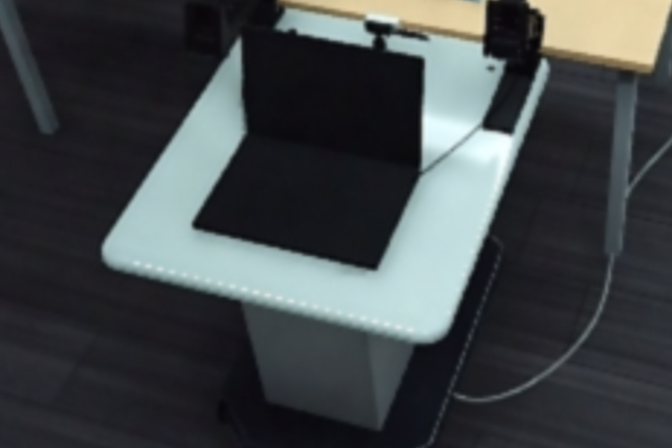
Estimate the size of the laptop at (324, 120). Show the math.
Physical size ≈ 41.0 cm
Endpoints: (294, 252), (343, 42)
Size in pixels = √((343 − 294)² + (252 − 42)²) = 216 px
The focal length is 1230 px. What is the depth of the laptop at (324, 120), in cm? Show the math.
Depth = focal length × physical size ÷ size in pixels = 1230 × 41.0 ÷ 216 = 233.5 cm
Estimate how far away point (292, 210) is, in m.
2.376
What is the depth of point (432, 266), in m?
2.294
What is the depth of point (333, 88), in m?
2.406
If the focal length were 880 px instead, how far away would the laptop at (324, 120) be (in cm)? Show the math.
Depth = focal length × physical size ÷ size in pixels = 880 × 41.0 ÷ 216 = 167.0 cm
